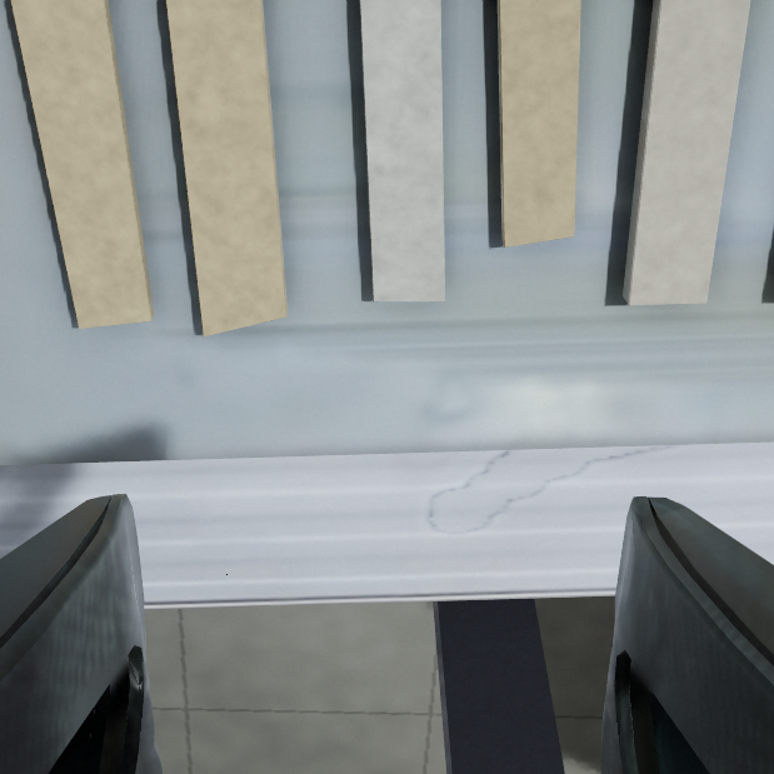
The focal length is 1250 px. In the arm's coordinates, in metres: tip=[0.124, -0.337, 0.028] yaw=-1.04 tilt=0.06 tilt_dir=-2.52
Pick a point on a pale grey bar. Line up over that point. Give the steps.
Pale grey bar: at (397, 109)
Where the gripper would land: (362, 105)
Gap right in the image ≈ 0.005 m
Gap up in the image ≈ 0.001 m
Image right, in the arm's axes = (cos(yaw), sin(yaw)) = (cos(-1.04), sin(-1.04)) = (0.506, -0.862)
Image up, in the arm's axes = (-sin(yaw), cos(yaw)) = (0.862, 0.506)
Move = gap right × image right + gap up × image up = 0.005 × (0.506, -0.862) + 0.001 × (0.862, 0.506) = (0.003, -0.004) m
Target = tip + move = (0.124, -0.337) + (0.003, -0.004) = (0.127, -0.341) m
Length of the move = √(0.003² + (-0.004)²) = 0.005 m
Already lined up (within 0.02 m)? 0.005 < 0.02, so yes
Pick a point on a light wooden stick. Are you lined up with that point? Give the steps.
Light wooden stick: at (225, 63)
Where the gripper would land: (362, 105)
Gap right in the image ≈ -0.019 m
Gap up in the image ≈ 0.008 m
Image right, in the arm's axes = (cos(yaw), sin(yaw)) = (cos(-1.04), sin(-1.04)) = (0.506, -0.862)
Image up, in the arm's axes = (-sin(yaw), cos(yaw)) = (0.862, 0.506)
Move = gap right × image right + gap up × image up = -0.019 × (0.506, -0.862) + 0.008 × (0.862, 0.506) = (-0.003, 0.020) m
Target = tip + move = (0.124, -0.337) + (-0.003, 0.020) = (0.121, -0.317) m
Length of the move = √((-0.003)² + 0.020²) = 0.02022 m
Lined up (within 0.02 m)? 0.02022 ≥ 0.02, so no
